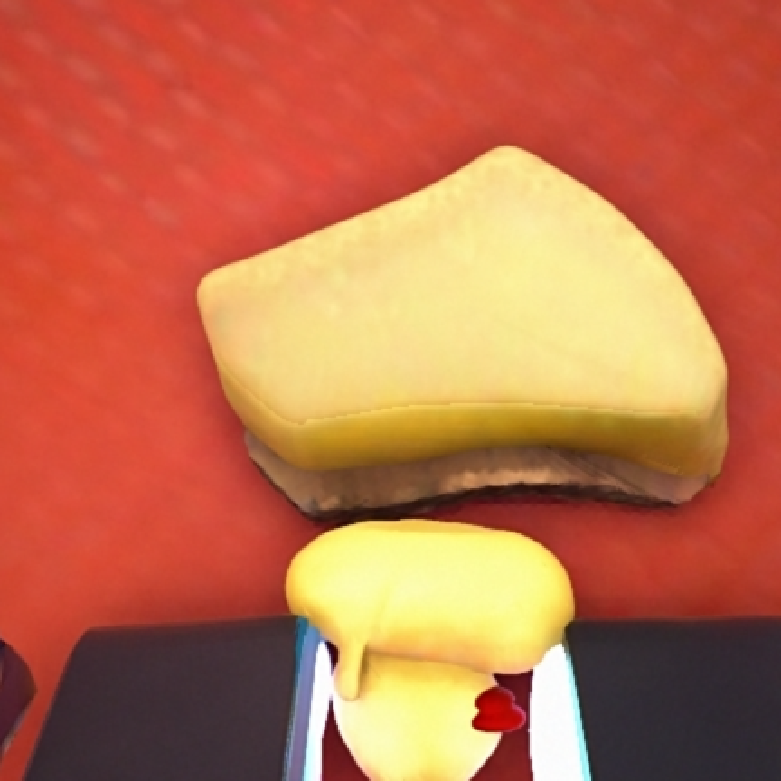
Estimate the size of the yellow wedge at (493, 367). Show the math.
Actual span ≈ 6.0 cm
Endpoints: (258, 469), (686, 284)
Span in the image = √((686 - 258)² + (469 - 284)²) = 466 px
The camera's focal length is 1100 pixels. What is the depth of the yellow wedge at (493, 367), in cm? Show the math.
Depth = focal length × actual span / span in the image = 1100 × 6.0 / 466 = 14.2 cm
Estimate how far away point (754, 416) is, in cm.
15.5
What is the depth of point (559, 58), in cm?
16.2
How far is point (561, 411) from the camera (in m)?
0.130
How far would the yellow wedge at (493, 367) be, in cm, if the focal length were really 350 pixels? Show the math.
Depth = focal length × actual span / span in the image = 350 × 6.0 / 466 = 4.5 cm
